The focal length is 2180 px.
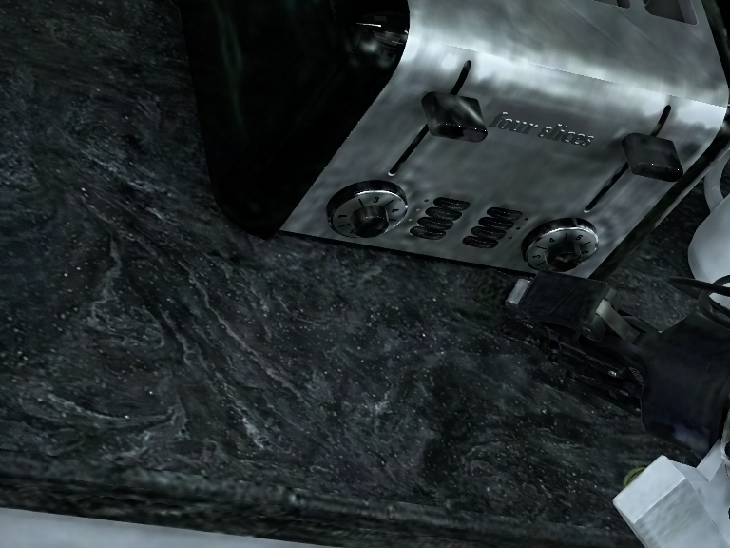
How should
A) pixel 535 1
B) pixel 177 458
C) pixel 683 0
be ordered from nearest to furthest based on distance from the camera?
pixel 177 458
pixel 535 1
pixel 683 0

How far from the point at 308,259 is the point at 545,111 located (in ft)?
0.568

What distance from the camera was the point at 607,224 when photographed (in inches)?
53.58

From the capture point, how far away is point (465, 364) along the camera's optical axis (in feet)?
4.364

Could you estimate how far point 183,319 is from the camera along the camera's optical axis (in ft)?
4.074

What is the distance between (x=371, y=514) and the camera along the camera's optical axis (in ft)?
4.026

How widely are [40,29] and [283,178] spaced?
185 millimetres

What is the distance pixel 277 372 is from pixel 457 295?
162 mm

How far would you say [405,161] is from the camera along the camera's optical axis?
50.03 inches

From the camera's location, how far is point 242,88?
4.236ft

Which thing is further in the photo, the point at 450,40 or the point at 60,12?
the point at 60,12

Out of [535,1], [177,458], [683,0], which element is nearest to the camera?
[177,458]

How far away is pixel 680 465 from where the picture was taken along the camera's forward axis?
116.5 cm

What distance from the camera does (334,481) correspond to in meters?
1.224

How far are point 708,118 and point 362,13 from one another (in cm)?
23.7

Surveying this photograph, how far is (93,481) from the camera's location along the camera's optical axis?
1.150 metres

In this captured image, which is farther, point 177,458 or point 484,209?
point 484,209

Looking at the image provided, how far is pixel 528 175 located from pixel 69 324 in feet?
0.962

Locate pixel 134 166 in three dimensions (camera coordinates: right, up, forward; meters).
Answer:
(-0.137, 0.063, 1.295)

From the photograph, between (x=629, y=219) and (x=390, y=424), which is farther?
(x=629, y=219)

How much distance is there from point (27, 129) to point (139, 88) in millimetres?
93

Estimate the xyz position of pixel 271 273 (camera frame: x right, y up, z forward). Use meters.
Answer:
(-0.056, 0.000, 1.297)

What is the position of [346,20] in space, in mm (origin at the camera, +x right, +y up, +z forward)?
(-10, 139, 1197)
